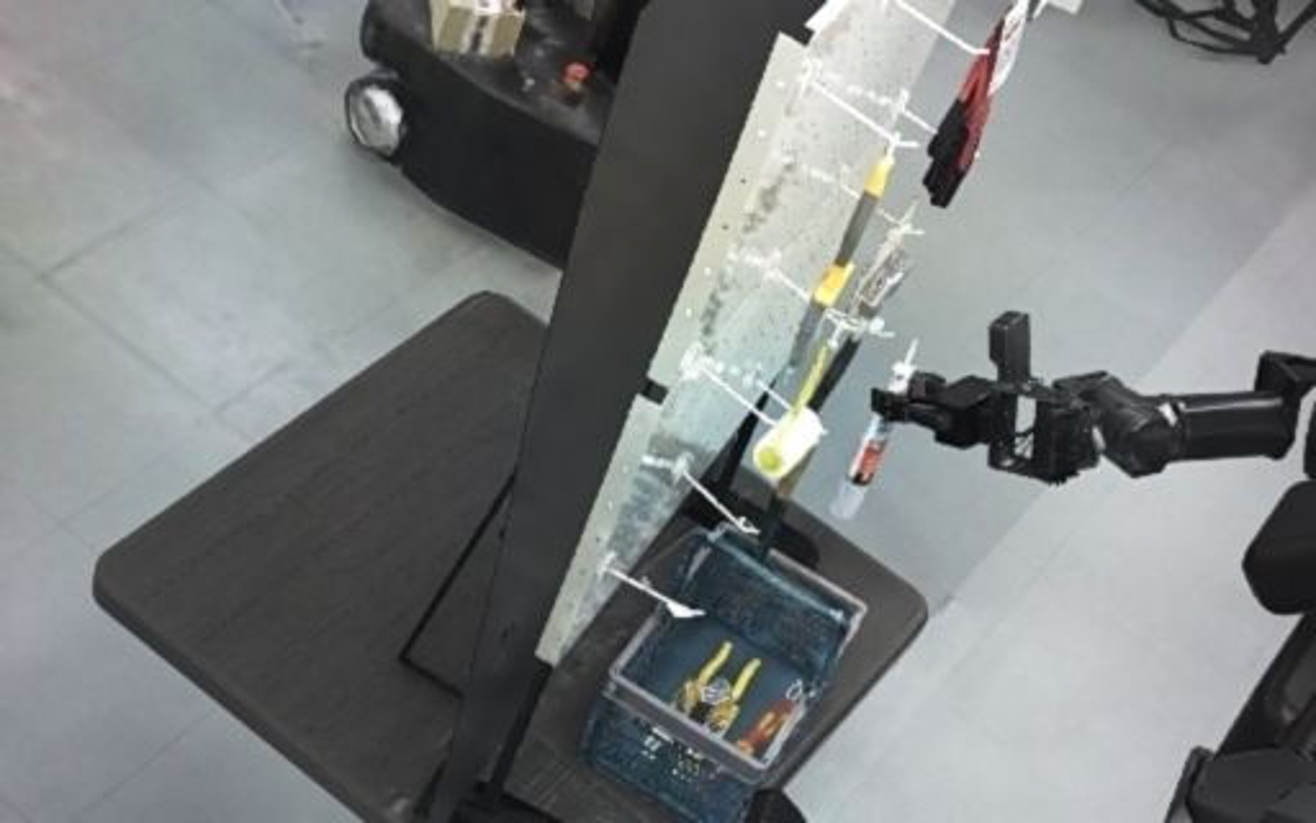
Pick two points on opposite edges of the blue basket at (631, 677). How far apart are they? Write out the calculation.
Physical size: about 33.1 cm
Edge pixels: (643, 799), (791, 561)
Size in the image = sqrt((791 - 643)^2 + (799 - 561)^2) = 280 px
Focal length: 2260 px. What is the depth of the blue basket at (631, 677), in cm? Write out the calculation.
Depth = focal length * physical size / size in the image = 2260 * 33.1 / 280 = 267.2 cm
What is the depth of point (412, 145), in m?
4.288
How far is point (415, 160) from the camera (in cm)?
430.2
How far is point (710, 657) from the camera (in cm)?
270.0
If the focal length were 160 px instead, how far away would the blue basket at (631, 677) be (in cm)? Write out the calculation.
Depth = focal length * physical size / size in the image = 160 * 33.1 / 280 = 18.9 cm
